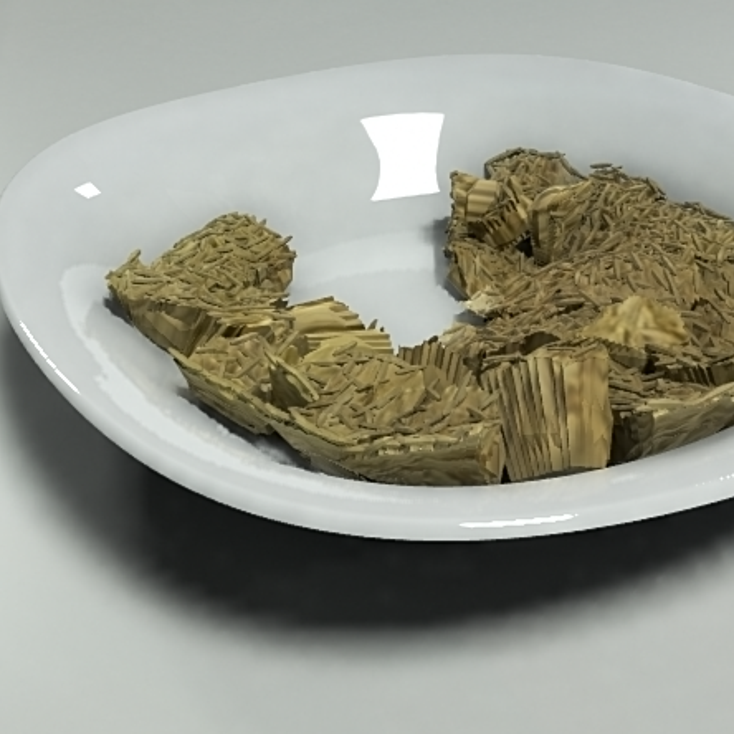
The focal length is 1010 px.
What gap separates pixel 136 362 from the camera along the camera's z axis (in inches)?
8.10

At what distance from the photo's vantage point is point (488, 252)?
10.73 inches

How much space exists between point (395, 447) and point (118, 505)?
0.238 feet

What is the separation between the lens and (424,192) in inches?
12.32

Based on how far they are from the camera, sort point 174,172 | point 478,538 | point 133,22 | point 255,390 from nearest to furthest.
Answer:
point 478,538 < point 255,390 < point 174,172 < point 133,22

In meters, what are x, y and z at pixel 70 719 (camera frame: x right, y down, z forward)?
(-0.049, 0.058, 0.162)

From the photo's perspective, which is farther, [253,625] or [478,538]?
[253,625]

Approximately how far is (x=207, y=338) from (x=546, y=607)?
0.093 metres

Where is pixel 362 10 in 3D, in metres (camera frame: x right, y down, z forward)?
(-0.003, -0.185, 0.538)

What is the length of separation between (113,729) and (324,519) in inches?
2.11

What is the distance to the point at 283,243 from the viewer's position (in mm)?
276

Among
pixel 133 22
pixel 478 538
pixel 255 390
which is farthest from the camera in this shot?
pixel 133 22

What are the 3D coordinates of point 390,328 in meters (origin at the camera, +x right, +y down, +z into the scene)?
(0.006, -0.010, 0.258)

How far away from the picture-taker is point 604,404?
171 millimetres

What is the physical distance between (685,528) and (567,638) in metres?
0.040

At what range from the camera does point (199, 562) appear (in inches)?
7.60

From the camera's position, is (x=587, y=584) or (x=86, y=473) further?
(x=86, y=473)

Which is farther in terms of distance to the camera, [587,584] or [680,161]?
[680,161]

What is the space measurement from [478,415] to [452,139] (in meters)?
0.165

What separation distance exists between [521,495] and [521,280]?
4.75 inches

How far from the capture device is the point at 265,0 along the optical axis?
0.559 metres

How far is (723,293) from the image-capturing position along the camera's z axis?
0.770 ft

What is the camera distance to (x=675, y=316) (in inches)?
8.18
